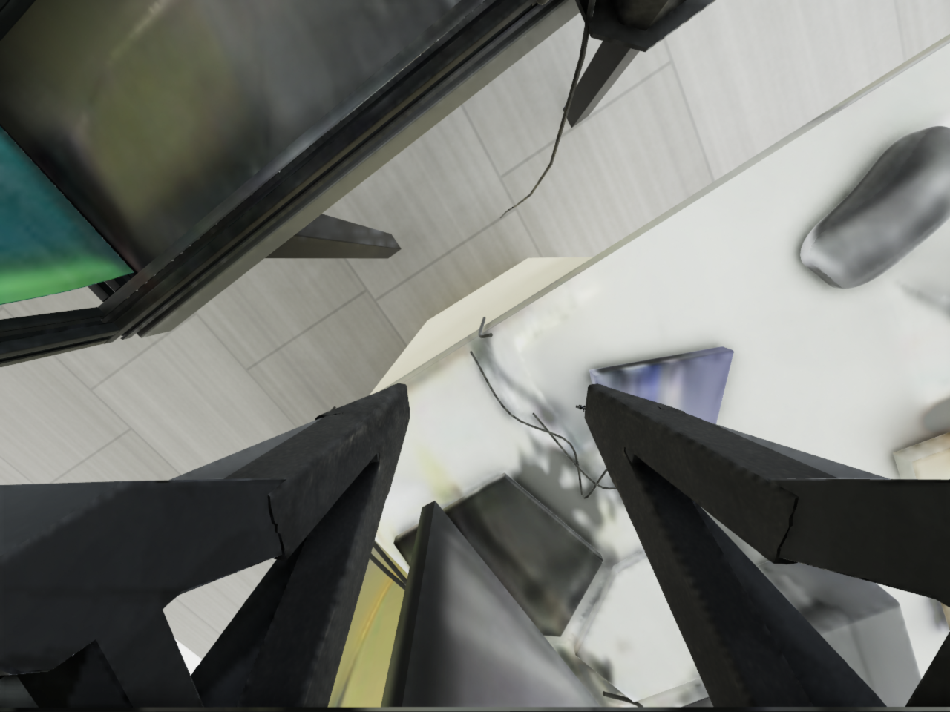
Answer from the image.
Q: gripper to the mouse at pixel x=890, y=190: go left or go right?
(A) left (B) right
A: B
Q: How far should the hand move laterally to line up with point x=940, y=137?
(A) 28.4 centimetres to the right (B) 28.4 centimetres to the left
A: A
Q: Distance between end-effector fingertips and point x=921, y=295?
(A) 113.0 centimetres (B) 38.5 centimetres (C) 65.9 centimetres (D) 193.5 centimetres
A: B
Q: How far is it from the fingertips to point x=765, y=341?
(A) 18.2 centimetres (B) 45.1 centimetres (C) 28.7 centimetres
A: C
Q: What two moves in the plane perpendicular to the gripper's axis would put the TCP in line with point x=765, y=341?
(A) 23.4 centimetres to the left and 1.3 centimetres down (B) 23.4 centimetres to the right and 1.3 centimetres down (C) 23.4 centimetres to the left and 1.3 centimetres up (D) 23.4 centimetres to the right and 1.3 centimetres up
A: B
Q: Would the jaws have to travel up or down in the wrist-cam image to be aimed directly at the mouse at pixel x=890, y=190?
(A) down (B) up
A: B
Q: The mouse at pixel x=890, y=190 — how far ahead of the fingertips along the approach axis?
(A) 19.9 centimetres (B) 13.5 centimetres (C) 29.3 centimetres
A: B
